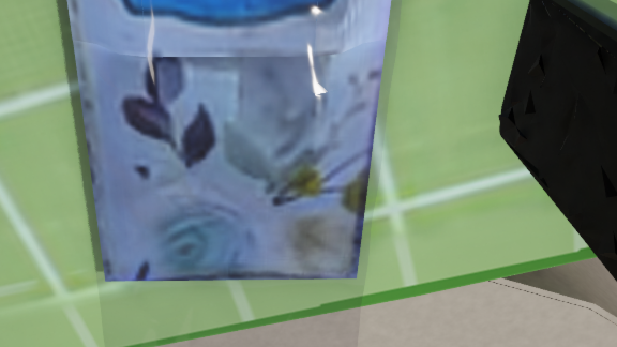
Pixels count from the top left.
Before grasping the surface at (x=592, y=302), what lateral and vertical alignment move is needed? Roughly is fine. 6 inches right, 7 inches down
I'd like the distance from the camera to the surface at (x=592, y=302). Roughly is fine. 11 inches
